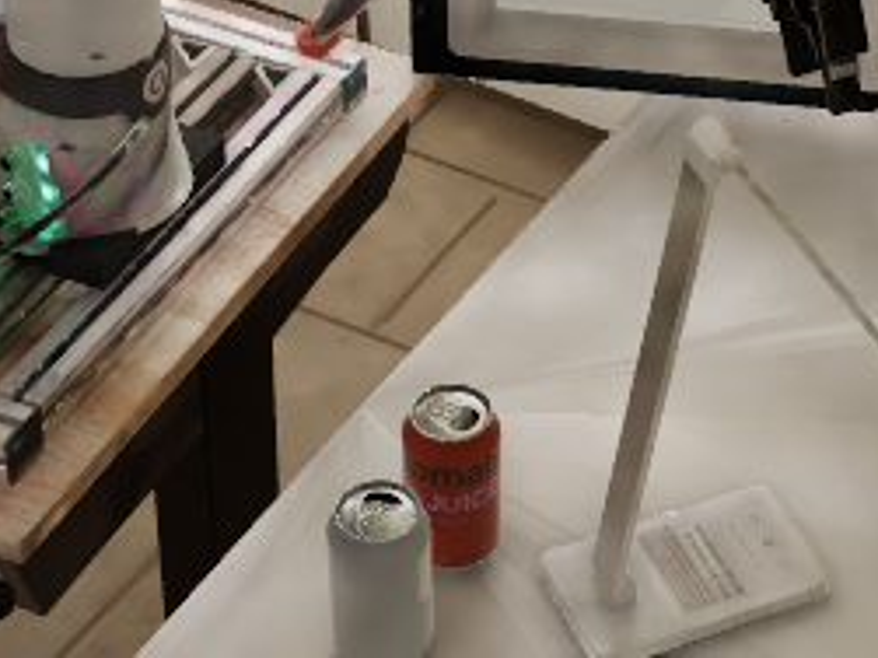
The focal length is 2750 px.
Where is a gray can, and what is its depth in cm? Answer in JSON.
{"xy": [365, 558], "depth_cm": 172.6}
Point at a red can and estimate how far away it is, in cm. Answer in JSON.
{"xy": [459, 418], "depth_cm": 181.7}
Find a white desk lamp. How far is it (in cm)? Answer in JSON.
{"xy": [624, 568], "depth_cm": 180.5}
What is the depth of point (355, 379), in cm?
310.8
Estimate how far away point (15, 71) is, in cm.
196.3
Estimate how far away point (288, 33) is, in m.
2.279
